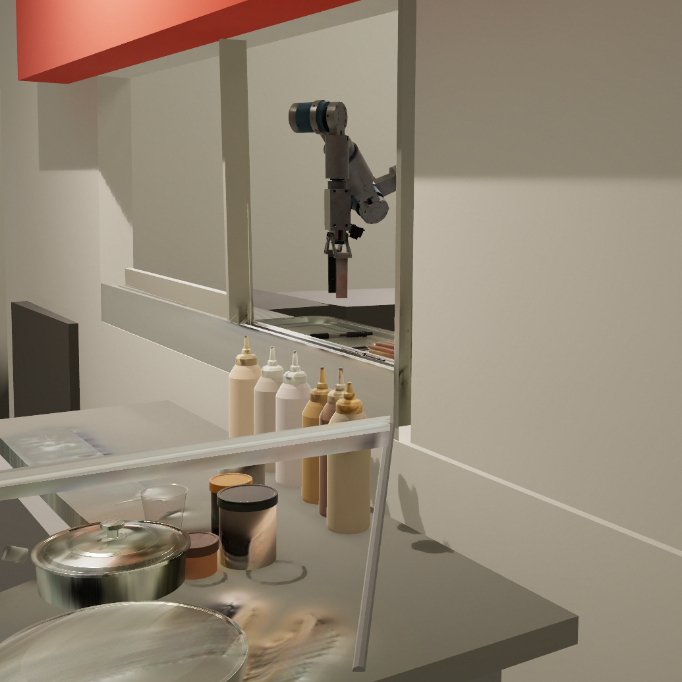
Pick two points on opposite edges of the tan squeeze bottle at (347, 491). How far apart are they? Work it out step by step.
True size ≈ 5.5 cm
Edge pixels: (326, 491), (370, 491)
Apparent size = 370 - 326 = 44 px
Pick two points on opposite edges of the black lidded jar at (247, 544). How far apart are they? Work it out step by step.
True size ≈ 6.8 cm
Edge pixels: (247, 512), (247, 569)
Apparent size = 569 - 512 = 57 px
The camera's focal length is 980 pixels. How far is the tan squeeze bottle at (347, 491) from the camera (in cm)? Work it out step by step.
Distance = focal length * true size / apparent size = 980 * 5.5 / 44 = 122.5 cm
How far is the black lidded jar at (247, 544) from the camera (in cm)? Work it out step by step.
Distance = focal length * true size / apparent size = 980 * 6.8 / 57 = 116.9 cm
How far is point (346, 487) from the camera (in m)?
1.229
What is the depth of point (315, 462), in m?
1.343
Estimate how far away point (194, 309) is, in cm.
193.4
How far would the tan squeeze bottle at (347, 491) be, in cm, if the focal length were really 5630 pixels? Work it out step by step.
Distance = focal length * true size / apparent size = 5630 * 5.5 / 44 = 703.8 cm
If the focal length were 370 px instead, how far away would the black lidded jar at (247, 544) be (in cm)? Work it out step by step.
Distance = focal length * true size / apparent size = 370 * 6.8 / 57 = 44.1 cm
